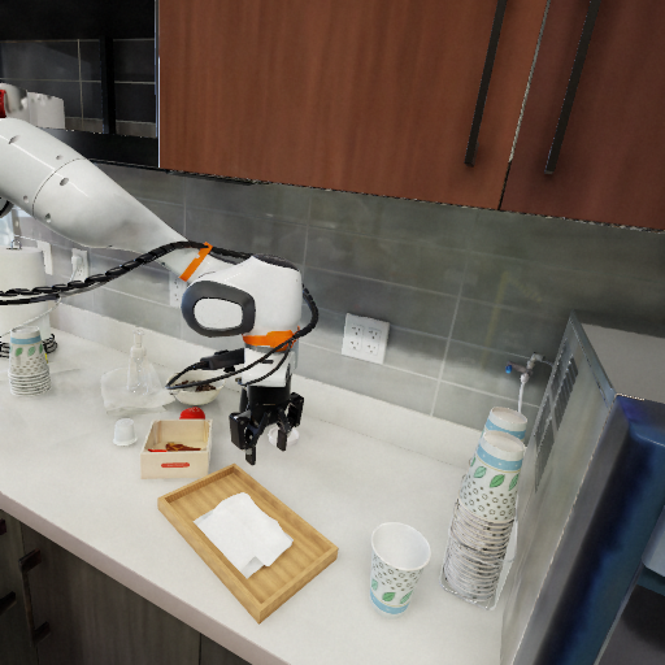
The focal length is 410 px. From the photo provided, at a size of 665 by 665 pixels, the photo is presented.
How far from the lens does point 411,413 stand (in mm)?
1043

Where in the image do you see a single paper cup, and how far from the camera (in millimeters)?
[390,570], 585 millimeters

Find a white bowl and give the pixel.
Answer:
(208, 398)

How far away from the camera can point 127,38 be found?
111.5 cm

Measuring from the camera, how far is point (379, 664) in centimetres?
56.0

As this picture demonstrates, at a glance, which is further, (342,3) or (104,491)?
(104,491)

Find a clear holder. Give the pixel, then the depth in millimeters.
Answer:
[487, 582], 643 millimeters

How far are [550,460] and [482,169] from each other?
0.432 meters

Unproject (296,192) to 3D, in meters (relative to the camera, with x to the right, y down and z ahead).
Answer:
(-0.090, -0.351, 1.039)

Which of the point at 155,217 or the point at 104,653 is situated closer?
the point at 155,217

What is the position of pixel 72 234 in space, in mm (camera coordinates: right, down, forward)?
(-355, -134, 564)

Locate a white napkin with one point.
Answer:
(260, 540)

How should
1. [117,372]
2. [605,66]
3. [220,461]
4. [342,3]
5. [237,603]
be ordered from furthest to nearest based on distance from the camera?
[117,372] → [220,461] → [237,603] → [342,3] → [605,66]

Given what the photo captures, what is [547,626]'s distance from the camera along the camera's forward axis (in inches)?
16.39

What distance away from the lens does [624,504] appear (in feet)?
1.125

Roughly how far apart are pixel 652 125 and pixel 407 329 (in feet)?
1.998

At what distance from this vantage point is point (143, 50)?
1.123 metres

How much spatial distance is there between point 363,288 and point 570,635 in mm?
765

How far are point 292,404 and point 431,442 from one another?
46.5 cm

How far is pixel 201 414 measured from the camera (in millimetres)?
1026

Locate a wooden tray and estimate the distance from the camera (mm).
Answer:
[312,568], 662 mm

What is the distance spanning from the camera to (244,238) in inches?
44.56
